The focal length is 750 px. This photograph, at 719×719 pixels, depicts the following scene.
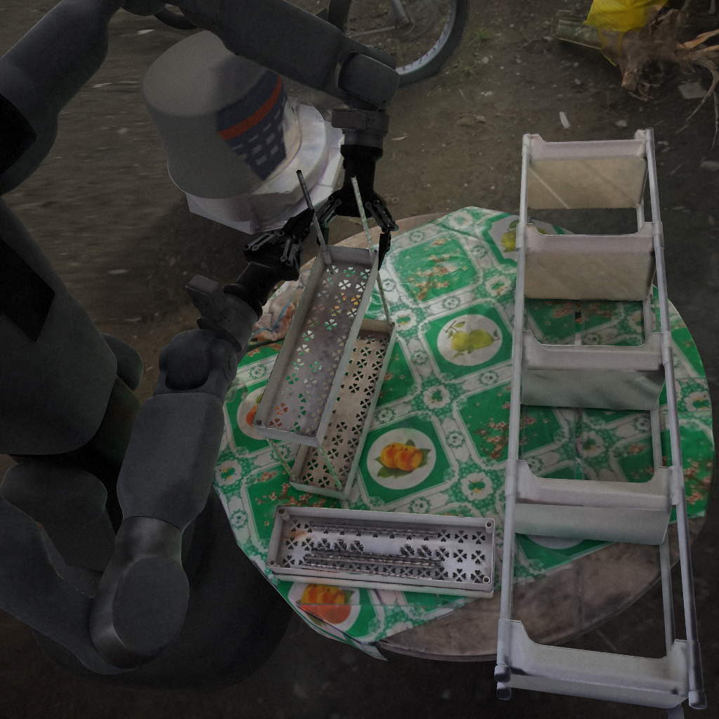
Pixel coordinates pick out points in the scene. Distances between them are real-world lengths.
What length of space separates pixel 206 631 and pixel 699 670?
903 millimetres

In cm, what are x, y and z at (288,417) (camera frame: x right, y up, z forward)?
(-10.5, -8.5, 110.4)

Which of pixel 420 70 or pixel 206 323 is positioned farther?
pixel 420 70

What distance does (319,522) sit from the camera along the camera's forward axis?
1.188 m

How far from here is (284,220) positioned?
223.3 centimetres

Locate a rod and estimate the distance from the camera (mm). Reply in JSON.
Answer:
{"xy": [391, 531], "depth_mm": 1151}

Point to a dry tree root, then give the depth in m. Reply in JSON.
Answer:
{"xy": [643, 55], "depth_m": 2.318}

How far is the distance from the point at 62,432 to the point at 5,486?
0.147m

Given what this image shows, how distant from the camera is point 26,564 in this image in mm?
743

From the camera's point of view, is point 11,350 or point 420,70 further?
point 420,70

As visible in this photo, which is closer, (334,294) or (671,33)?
(334,294)

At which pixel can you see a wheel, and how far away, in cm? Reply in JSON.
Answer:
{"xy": [455, 22], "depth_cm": 253.9}

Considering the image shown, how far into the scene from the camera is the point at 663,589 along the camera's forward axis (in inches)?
42.21

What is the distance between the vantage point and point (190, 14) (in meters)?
1.071

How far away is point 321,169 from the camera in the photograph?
229.4cm

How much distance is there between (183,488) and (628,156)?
98.2cm

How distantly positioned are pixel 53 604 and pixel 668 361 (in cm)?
87.7

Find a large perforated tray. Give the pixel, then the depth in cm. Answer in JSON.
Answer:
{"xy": [302, 312], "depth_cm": 118.8}

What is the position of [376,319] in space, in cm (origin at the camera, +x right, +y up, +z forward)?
(3.0, 7.3, 137.7)

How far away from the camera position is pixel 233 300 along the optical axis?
3.415ft

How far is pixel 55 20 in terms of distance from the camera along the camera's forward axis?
0.952 metres
